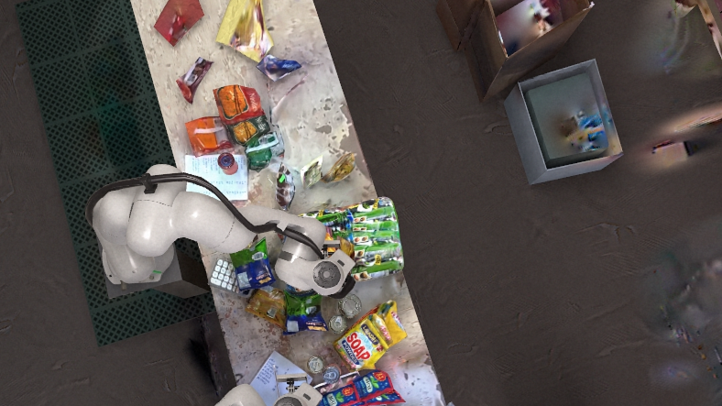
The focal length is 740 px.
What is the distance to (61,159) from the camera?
3.34 metres

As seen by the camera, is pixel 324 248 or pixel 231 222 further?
pixel 324 248

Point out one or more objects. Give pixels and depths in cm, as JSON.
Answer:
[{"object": "yellow detergent bag", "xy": [353, 351], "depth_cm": 220.2}, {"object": "orange packet", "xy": [206, 136], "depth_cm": 237.4}, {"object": "gold packet", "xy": [268, 297], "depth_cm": 225.9}]

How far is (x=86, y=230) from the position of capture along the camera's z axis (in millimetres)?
3278

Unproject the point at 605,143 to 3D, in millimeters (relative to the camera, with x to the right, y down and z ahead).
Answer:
(1046, -255, 3211)

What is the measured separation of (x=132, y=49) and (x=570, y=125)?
2.04 metres

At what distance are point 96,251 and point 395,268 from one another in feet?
5.39

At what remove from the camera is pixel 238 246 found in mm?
1728

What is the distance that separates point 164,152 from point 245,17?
112.7 centimetres

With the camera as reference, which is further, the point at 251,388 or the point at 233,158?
the point at 233,158

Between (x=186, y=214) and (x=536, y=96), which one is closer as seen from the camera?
(x=186, y=214)

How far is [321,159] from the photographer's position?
234.9cm

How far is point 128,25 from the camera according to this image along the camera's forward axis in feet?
11.39

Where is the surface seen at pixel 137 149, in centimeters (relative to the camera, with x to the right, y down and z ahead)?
(-103.1, -24.6, 335.7)

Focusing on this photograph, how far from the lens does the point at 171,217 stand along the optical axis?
65.53 inches

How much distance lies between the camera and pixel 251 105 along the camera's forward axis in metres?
2.29

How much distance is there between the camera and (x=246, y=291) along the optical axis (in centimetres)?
228.8

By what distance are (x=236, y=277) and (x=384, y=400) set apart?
1.910ft
